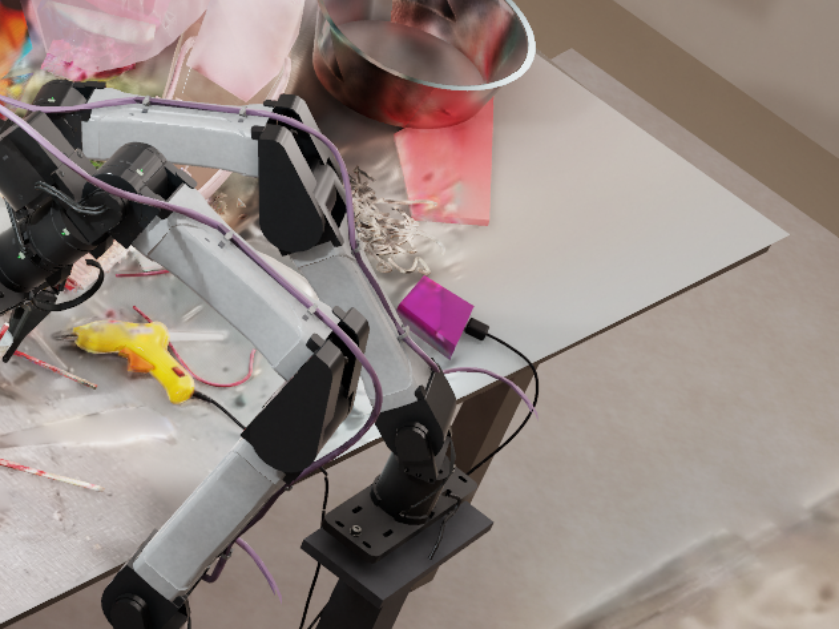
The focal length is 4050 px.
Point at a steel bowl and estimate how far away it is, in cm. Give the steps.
Location: (403, 24)
Opposite edges: (315, 31), (533, 35)
Apparent size = sqrt((533 - 315)^2 + (35 - 31)^2) = 218 px
Physical size: about 26.9 cm
Depth = focal length * physical size / apparent size = 4050 * 26.9 / 218 = 499.7 cm
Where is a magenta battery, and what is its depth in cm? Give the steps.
Location: (440, 311)
Opposite edges: (405, 297), (462, 333)
Apparent size = sqrt((462 - 405)^2 + (333 - 297)^2) = 67 px
Physical size: about 7.4 cm
Depth = focal length * physical size / apparent size = 4050 * 7.4 / 67 = 447.3 cm
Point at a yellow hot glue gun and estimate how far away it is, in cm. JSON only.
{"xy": [88, 337], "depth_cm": 416.0}
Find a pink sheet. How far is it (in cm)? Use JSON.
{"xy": [430, 168], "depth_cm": 465.6}
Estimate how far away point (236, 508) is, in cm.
356.8
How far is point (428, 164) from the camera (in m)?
4.661
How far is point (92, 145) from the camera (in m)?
3.913
